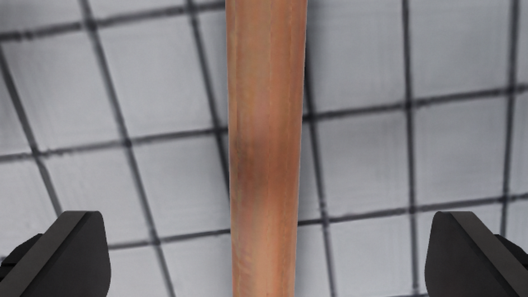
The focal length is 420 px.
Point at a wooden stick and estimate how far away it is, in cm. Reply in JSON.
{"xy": [258, 202], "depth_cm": 15.5}
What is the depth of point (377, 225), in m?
0.189
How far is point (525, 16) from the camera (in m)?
0.155
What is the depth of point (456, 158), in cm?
17.7
